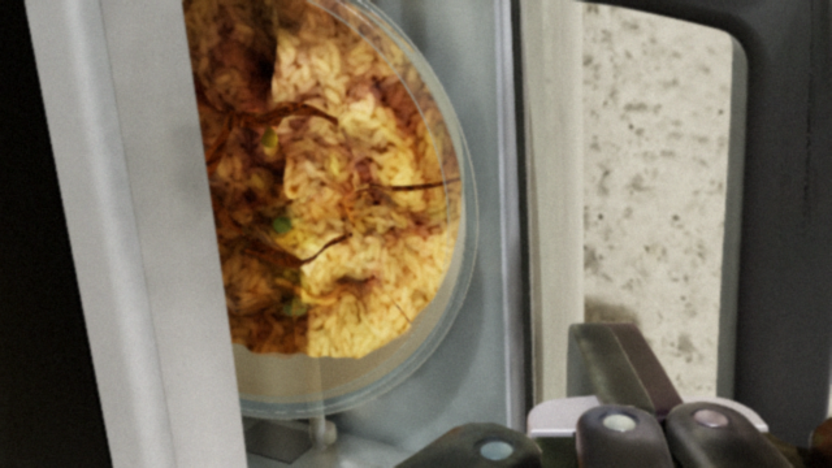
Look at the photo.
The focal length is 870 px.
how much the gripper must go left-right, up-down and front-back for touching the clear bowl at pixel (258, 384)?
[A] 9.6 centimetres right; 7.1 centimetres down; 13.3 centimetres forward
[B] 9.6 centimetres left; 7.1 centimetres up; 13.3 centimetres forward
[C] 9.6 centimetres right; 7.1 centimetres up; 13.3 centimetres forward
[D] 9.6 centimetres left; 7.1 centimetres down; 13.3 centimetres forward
[D]
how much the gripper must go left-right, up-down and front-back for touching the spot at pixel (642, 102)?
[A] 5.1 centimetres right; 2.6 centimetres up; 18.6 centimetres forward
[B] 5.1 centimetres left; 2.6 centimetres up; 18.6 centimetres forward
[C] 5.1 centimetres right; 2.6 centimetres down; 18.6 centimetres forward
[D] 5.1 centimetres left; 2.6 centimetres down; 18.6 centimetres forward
[A]
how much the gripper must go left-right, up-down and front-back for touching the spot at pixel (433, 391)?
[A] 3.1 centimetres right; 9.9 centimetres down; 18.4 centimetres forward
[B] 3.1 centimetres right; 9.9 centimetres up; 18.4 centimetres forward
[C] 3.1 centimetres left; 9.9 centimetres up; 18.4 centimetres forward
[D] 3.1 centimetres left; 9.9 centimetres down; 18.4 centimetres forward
[D]
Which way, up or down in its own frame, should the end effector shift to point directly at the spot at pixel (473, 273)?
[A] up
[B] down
[B]
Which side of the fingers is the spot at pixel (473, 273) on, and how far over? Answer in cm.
1.5 centimetres left
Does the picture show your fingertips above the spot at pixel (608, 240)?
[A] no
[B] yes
[A]
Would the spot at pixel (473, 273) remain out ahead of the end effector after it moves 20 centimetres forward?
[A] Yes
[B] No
[B]
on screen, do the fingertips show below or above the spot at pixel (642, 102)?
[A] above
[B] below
[B]
